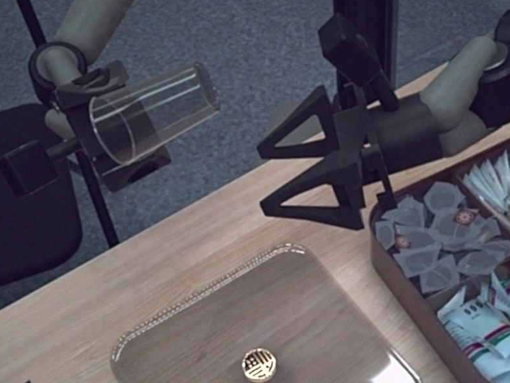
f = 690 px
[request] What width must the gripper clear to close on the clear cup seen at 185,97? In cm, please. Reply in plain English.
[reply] The width of the clear cup seen at 185,97 is 5.5cm.
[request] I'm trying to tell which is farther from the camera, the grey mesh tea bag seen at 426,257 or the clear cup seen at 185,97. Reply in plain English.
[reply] Looking at the grey mesh tea bag seen at 426,257 and the clear cup seen at 185,97, the one further back is the grey mesh tea bag.
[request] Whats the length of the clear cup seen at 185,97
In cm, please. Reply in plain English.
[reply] The object referred to as the clear cup seen at 185,97 is roughly 10.9cm long.
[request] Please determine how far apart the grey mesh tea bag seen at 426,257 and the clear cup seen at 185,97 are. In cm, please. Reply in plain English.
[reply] Measured in 3D, the distance from the grey mesh tea bag seen at 426,257 to the clear cup seen at 185,97 is 30.4cm.
